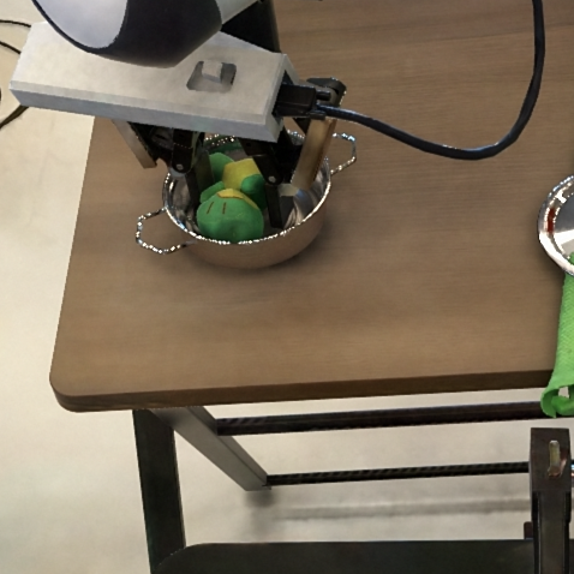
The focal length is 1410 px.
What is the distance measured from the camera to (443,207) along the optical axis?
839 mm

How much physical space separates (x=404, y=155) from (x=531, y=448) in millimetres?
312

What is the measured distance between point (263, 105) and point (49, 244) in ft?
4.170

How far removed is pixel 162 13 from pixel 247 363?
290 millimetres

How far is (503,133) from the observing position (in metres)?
0.875

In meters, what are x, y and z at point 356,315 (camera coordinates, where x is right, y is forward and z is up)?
(0.038, 0.790, -0.016)

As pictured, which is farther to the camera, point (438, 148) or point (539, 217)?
point (539, 217)

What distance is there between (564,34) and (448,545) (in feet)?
1.414

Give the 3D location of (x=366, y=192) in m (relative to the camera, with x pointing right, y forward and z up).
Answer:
(0.048, 0.855, 0.057)

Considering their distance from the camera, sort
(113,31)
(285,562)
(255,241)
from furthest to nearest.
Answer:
(255,241) → (285,562) → (113,31)

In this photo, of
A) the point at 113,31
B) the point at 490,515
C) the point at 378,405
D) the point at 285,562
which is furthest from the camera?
the point at 378,405

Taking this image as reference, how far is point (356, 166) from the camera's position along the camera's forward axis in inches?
34.32

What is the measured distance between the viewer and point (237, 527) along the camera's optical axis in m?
1.545

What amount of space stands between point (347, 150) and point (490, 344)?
0.591 ft

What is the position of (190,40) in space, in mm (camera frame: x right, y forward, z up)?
(-37, 544, 95)

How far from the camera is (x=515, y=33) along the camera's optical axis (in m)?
0.940

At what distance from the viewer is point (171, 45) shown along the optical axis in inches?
21.34

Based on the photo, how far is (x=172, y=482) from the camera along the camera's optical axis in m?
1.150

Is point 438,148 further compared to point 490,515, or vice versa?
point 490,515

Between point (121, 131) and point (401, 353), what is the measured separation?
0.202 meters

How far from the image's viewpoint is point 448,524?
4.972 feet

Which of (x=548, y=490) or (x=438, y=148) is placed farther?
(x=438, y=148)

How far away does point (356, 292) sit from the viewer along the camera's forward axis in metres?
0.801
